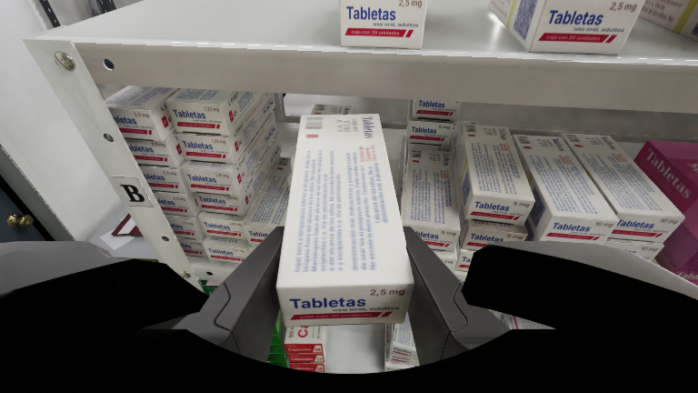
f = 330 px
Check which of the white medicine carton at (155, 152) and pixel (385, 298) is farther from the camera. The white medicine carton at (155, 152), I'd say.
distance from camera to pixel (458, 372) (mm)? The camera is 16 millimeters from pixel (458, 372).
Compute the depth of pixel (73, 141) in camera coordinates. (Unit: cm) It's about 158.2 centimeters away.
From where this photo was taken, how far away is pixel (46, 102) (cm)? About 144.6 centimeters from the camera.
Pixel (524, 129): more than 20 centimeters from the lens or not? yes
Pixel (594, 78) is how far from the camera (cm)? It's roughly 16.6 centimeters from the lens.
